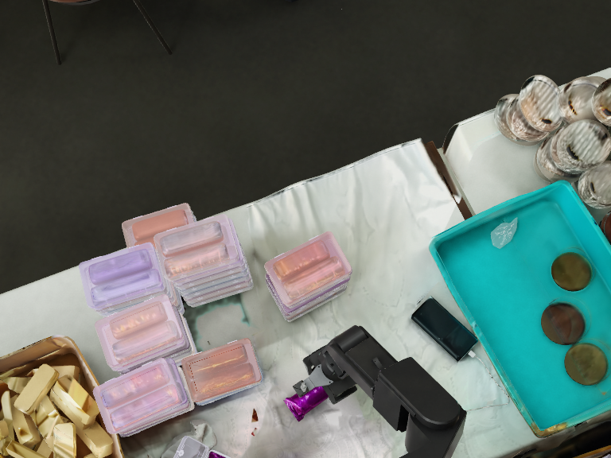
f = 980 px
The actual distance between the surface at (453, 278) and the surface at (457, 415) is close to 1.8ft.
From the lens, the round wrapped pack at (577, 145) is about 6.9ft away.
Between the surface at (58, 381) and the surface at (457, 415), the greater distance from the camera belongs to the surface at (58, 381).
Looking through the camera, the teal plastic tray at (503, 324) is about 7.2ft away.
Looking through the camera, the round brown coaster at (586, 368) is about 7.1ft away.
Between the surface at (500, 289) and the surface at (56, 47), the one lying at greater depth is the surface at (56, 47).
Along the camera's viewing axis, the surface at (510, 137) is 7.6ft out.
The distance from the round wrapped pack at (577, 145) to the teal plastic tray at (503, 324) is 1.4ft.
